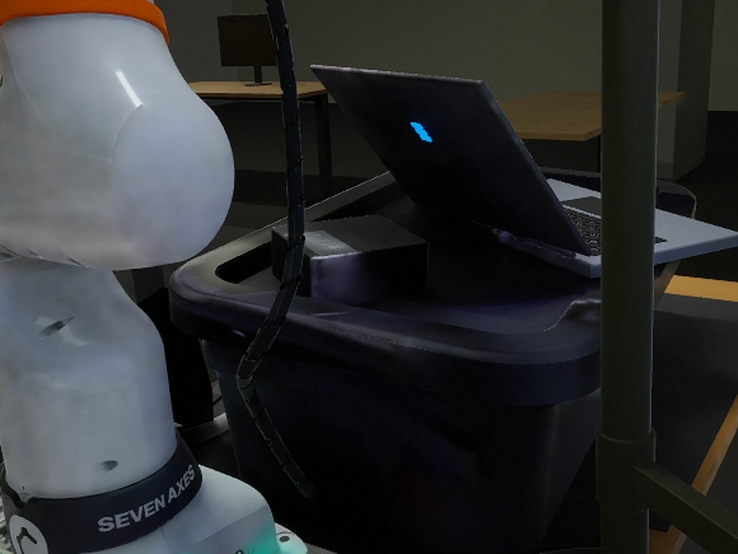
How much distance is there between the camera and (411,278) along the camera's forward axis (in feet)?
2.63

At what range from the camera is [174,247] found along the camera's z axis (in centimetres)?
46.7

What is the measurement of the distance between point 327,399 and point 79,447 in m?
0.26

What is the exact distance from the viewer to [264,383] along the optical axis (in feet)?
2.55

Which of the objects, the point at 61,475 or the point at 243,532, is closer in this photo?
the point at 61,475

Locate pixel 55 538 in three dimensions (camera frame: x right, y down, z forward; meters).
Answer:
(-0.191, 0.159, 0.537)

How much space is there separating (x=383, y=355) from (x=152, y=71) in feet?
0.97

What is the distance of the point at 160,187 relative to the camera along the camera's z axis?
1.458 feet

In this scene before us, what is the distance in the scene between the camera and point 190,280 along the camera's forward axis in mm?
779

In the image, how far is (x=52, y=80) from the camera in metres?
0.45

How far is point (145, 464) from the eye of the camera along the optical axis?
1.817 ft

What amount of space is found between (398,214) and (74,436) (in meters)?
0.62

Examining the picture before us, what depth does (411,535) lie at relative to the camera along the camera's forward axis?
76.8 centimetres

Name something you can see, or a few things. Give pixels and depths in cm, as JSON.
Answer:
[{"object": "laptop", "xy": [481, 158], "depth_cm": 83.8}]

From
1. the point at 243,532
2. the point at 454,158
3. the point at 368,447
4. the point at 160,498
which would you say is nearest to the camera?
the point at 160,498

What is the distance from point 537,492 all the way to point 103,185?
453 millimetres

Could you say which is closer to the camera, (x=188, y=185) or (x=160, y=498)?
(x=188, y=185)

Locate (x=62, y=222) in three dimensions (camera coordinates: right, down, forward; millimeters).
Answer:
(-158, -28, 456)
